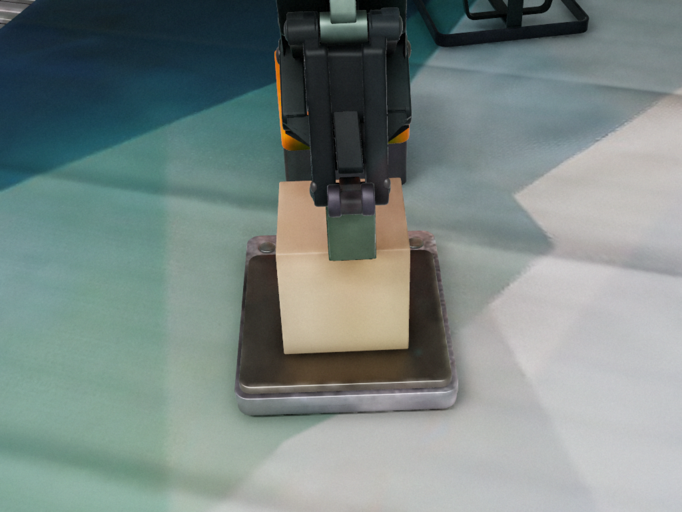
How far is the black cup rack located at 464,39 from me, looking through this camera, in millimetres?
~763 millimeters

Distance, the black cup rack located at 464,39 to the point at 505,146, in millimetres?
~145 millimeters

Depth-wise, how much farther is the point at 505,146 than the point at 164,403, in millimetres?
~172 millimeters

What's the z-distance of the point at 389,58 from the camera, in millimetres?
~391 millimeters

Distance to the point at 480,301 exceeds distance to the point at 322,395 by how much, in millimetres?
~71 millimeters

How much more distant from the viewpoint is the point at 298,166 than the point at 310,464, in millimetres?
~154 millimeters

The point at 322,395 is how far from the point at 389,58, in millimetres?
~162 millimeters

